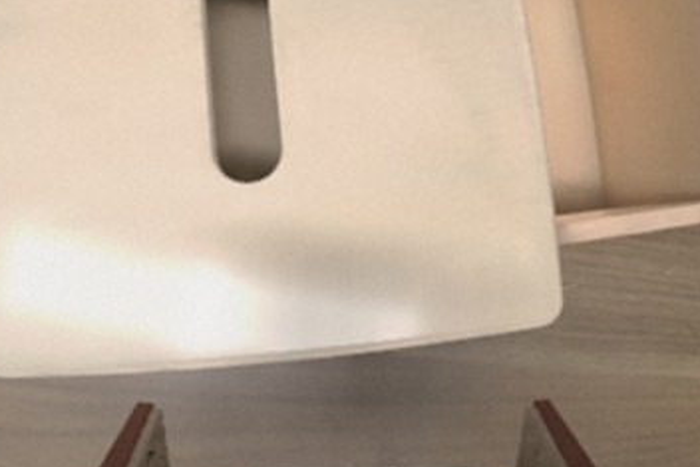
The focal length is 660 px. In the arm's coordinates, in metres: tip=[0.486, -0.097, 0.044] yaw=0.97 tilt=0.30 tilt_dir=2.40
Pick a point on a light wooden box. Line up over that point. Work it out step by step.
Light wooden box: pixel (352, 34)
Spot straight below the gripper: (320, 346)
Offset right in the image ≈ 0.003 m
Offset up in the image ≈ 0.096 m
Image right, in the arm's axes = (cos(yaw), sin(yaw)) = (cos(0.97), sin(0.97)) = (0.565, 0.825)
Image up, in the arm's axes = (-sin(yaw), cos(yaw)) = (-0.825, 0.565)
Move = offset right · image right + offset up · image up = 0.003 · (0.565, 0.825) + 0.096 · (-0.825, 0.565) = (-0.078, 0.057) m
New position = tip + move = (0.486, -0.097) + (-0.078, 0.057) = (0.408, -0.040) m
Distance to move = √((-0.078)² + 0.057²) = 0.097 m
Lined up before the move (within 0.02 m)? 0.097 ≥ 0.02, so no
